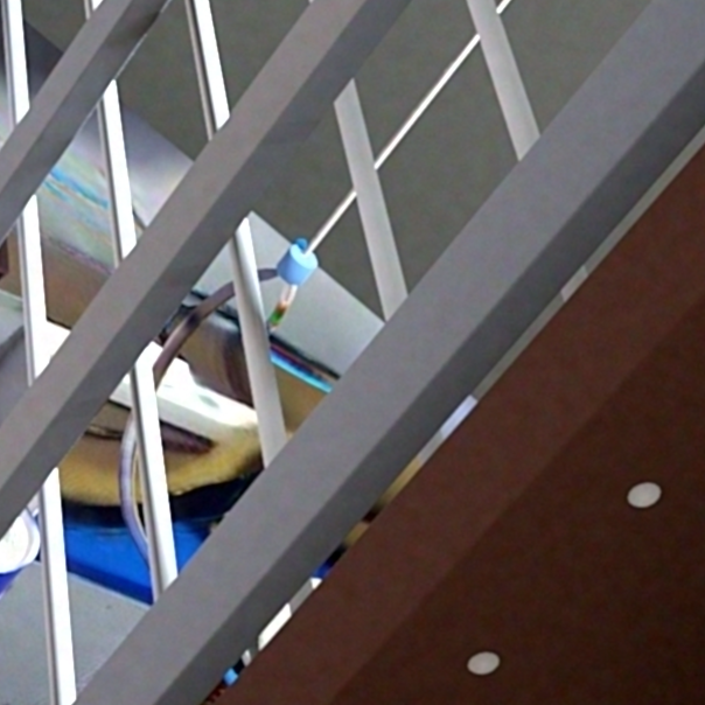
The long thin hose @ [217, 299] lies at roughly 6.4 feet from the camera.
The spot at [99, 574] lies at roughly 8.0 feet from the camera.
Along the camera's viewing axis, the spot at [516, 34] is 12.4 feet out.
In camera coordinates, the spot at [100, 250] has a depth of 9.0 feet.
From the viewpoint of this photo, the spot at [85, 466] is 7.9 feet away.
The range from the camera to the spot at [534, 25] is 12.4 feet.
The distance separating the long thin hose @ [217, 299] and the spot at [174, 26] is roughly 5.9 feet.
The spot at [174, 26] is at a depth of 12.1 feet.
